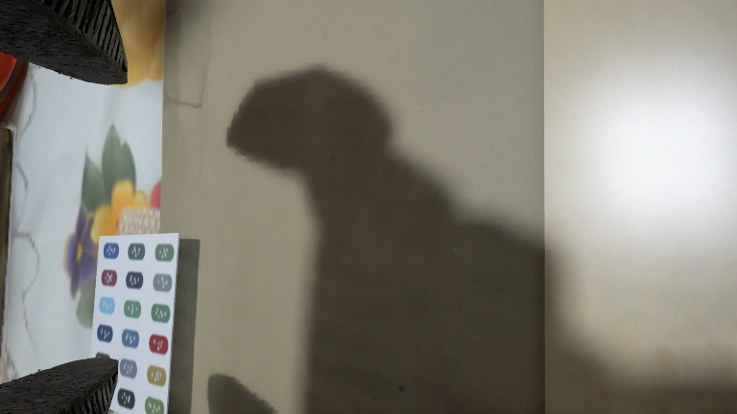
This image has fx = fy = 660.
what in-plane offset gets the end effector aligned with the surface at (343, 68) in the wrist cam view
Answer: 2.5 inches to the right and 1.9 inches up
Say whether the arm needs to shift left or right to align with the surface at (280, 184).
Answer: right
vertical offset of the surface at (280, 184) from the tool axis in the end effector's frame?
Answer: 0.5 inches up
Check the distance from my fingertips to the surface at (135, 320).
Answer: 2.2 inches
